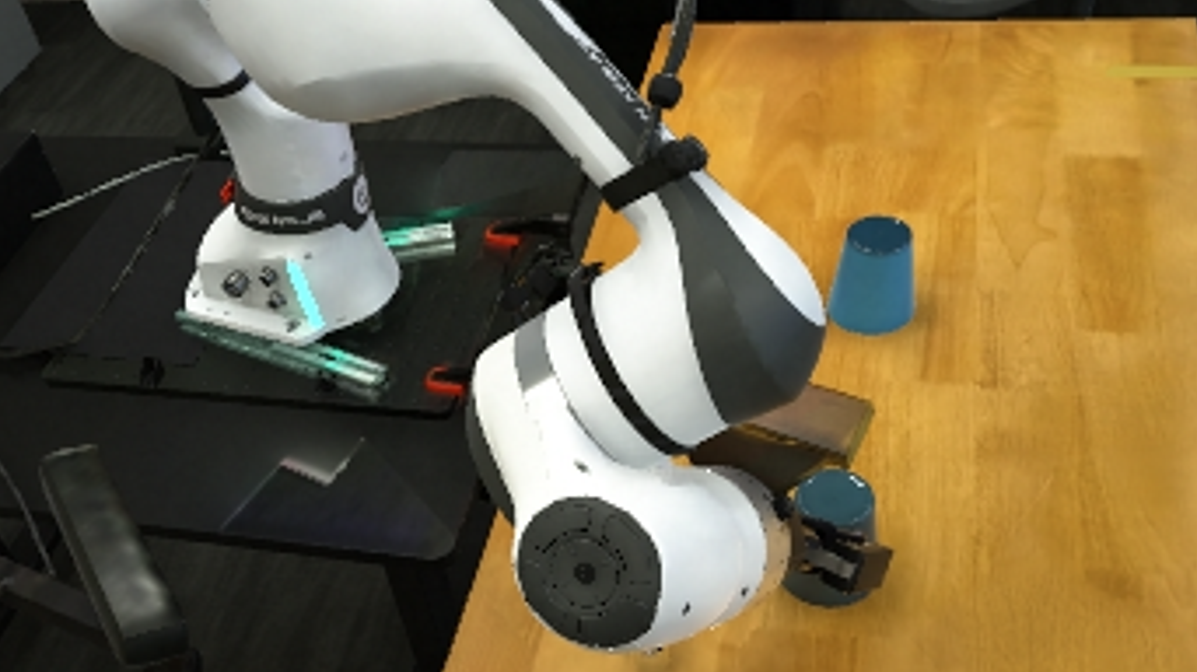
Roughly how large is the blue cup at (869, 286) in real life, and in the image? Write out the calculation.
Actual size ~ 10.4 cm
Edges: (869, 217), (869, 336)
Size in pixels = 336 - 217 = 119 px
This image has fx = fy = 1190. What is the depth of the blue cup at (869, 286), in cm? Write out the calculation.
Distance = focal length * actual size / size in pixels = 1190 * 10.4 / 119 = 104.0 cm
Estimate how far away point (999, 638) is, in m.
0.85
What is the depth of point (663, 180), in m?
0.53
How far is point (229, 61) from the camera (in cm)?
98.6
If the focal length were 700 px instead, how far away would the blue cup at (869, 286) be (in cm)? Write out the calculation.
Distance = focal length * actual size / size in pixels = 700 * 10.4 / 119 = 61.2 cm
